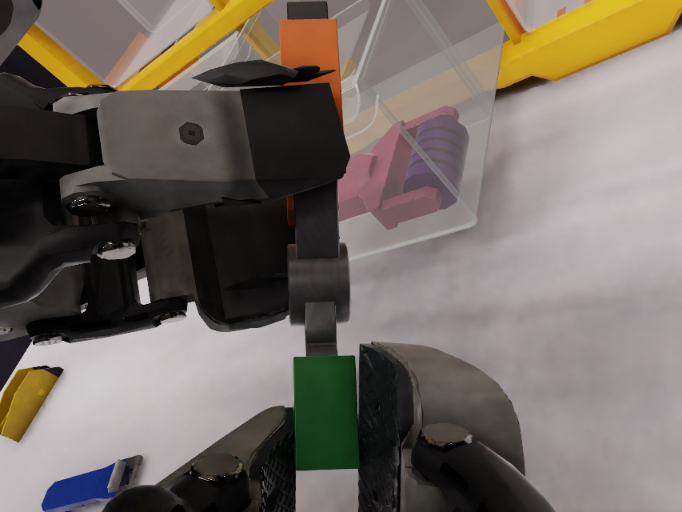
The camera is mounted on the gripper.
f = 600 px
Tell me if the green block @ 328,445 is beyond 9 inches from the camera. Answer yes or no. No.
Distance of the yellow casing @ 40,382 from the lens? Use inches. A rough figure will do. I'd estimate 19 inches.
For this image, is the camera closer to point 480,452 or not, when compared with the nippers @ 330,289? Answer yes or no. Yes.
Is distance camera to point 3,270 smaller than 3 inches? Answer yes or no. No.
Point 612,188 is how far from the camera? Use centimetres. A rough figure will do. Its depth is about 23 centimetres.
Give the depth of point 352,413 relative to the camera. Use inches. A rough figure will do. Roughly 5 inches.
